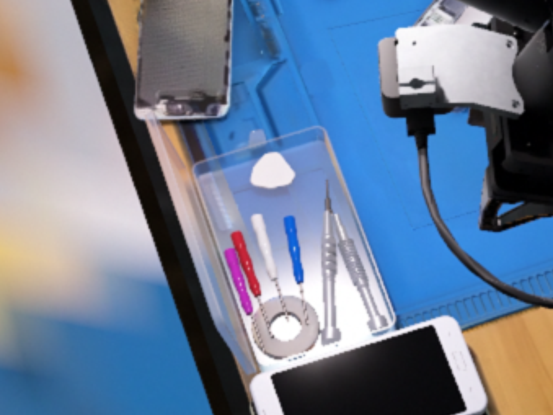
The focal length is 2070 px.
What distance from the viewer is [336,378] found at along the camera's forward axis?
4.623ft

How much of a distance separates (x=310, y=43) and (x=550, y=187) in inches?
17.40

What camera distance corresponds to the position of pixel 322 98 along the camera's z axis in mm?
1562

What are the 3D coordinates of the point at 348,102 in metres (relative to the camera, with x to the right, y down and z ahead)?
(0.054, -0.079, 1.559)

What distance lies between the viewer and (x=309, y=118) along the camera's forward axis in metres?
1.555

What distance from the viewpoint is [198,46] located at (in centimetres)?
158.4

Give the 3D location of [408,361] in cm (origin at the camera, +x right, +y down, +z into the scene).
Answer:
(9.0, 10.5, 141.1)

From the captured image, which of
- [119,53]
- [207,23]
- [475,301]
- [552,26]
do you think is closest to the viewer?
[552,26]

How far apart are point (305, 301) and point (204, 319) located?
1.634 feet

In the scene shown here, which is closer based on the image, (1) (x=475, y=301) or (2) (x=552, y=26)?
(2) (x=552, y=26)

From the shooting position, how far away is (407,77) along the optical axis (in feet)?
3.729

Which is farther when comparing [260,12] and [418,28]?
[260,12]

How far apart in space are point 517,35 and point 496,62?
0.034m

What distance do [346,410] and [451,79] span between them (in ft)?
1.049

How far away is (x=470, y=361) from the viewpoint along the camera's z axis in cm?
140.7

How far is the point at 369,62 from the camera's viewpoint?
5.163 ft

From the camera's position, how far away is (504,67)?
1172 millimetres
